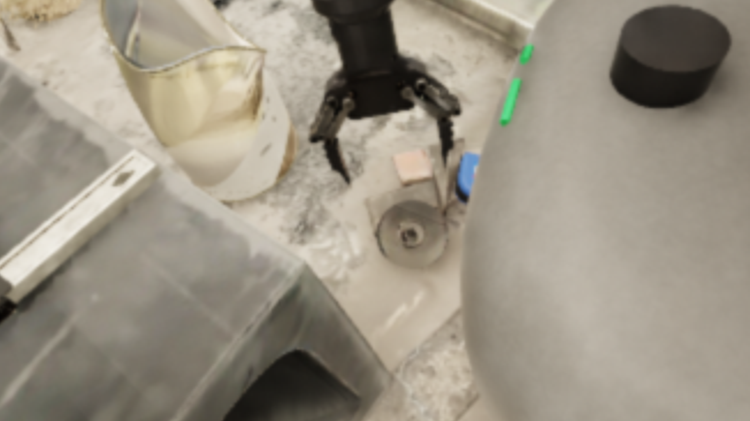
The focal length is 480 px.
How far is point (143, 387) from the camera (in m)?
0.230
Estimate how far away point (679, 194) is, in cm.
26.3
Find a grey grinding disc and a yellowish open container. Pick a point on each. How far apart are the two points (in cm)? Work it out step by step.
Grey grinding disc: pixel (401, 215), depth ≈ 55.6 cm
Yellowish open container: pixel (212, 125), depth ≈ 53.4 cm
Difference across the image ≈ 23.3 cm
Depth difference = 55.6 − 53.4 = 2.2 cm
Distance = √(difference across the image² + depth difference²) = √(23.3² + 2.2²) = 23.4 cm
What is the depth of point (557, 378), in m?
0.245
